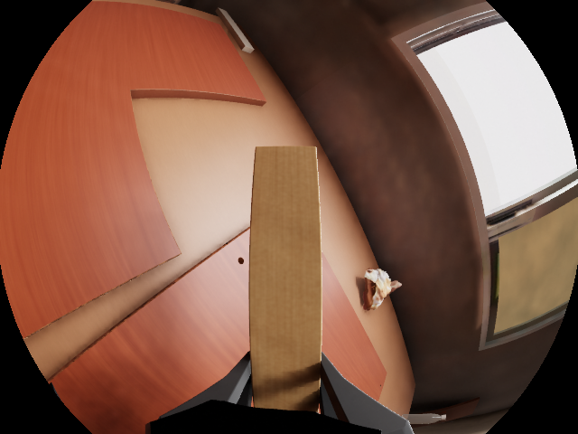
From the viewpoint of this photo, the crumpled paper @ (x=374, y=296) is 41.4 cm away.
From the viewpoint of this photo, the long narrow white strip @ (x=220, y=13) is 39.7 cm away.
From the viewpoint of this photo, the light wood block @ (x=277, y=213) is 10.9 cm away.
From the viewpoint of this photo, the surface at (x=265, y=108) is 39.7 cm away.
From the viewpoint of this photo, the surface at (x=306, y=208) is 11.0 cm away.
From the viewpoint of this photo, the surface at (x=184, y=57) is 23.7 cm away.
